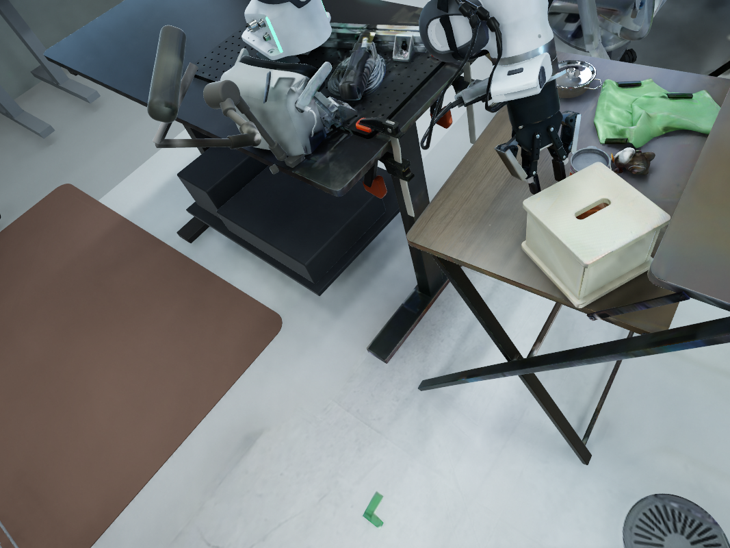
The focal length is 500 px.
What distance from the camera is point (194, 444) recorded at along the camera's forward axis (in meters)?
1.57

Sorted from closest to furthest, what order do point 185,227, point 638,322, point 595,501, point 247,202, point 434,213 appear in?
1. point 638,322
2. point 434,213
3. point 595,501
4. point 247,202
5. point 185,227

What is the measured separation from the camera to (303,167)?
996 mm

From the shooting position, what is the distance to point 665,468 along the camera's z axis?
4.009 feet

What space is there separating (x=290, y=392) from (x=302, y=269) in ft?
1.27

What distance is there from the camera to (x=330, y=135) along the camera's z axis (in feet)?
3.40

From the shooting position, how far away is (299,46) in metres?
1.10

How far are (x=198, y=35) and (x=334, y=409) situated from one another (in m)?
1.13

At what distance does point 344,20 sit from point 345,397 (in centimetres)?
105.2

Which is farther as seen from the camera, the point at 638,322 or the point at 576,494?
the point at 576,494

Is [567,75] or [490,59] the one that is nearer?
[567,75]

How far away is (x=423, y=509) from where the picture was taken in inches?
51.40

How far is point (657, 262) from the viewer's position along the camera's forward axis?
632mm

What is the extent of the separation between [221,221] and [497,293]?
1028 mm

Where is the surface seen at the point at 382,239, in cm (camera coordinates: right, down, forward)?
(6.4, -12.9, 187.5)

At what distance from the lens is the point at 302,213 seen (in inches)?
65.52

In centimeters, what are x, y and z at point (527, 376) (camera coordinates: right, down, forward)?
(35.6, 22.3, 108.5)

